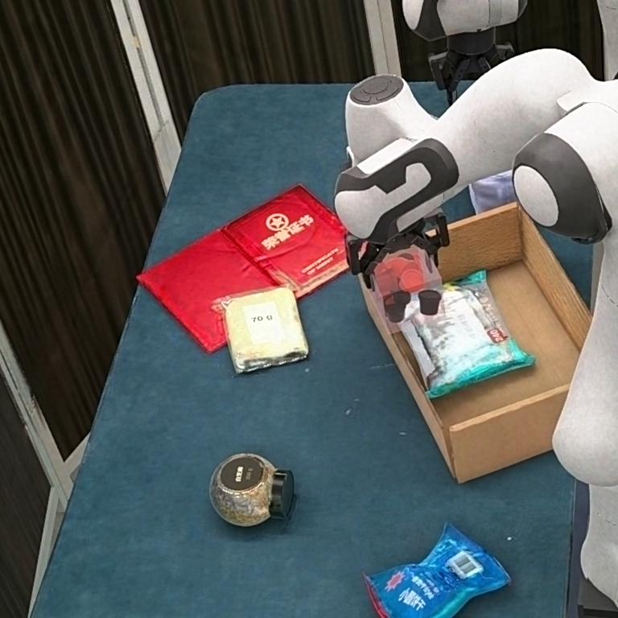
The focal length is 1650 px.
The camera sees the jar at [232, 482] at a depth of 2.2 m.
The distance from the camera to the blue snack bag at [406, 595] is 2.1 m.
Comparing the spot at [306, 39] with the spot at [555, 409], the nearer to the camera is the spot at [555, 409].
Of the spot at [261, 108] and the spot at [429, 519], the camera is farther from the spot at [261, 108].
